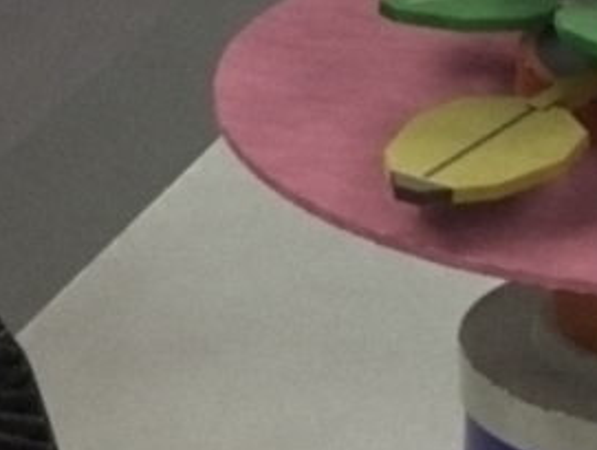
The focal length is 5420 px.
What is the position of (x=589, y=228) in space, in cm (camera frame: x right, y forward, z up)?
(5.8, 108.1, -0.1)

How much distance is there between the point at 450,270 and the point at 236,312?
0.197 feet

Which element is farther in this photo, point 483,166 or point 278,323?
point 278,323

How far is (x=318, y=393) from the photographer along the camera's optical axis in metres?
1.284

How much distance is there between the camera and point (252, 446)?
4.125 feet

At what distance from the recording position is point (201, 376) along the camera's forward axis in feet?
4.238

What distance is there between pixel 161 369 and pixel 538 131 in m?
0.231

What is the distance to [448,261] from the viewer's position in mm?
1068

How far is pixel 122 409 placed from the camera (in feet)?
4.180

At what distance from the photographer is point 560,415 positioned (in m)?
1.134

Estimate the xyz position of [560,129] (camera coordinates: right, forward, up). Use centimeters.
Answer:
(5.3, 108.5, 1.9)

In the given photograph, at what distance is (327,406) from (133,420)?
0.152 ft

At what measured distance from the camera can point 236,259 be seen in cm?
135.5

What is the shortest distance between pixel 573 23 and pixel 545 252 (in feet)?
0.152

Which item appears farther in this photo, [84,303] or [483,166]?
[84,303]

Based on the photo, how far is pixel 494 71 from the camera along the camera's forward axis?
115.6 cm
